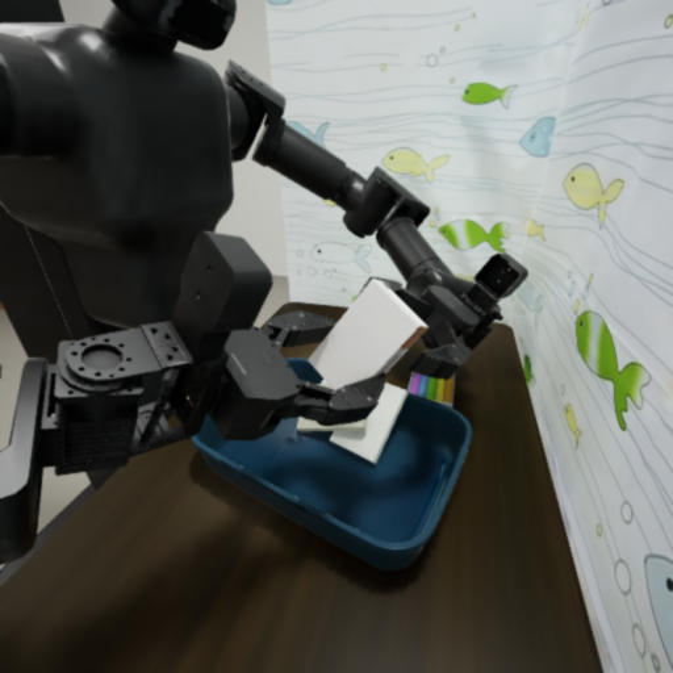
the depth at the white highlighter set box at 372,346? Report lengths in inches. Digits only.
15.4
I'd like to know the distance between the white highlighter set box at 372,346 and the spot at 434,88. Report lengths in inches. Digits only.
25.3
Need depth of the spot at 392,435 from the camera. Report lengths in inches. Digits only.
23.0
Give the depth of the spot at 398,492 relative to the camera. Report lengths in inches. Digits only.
19.4
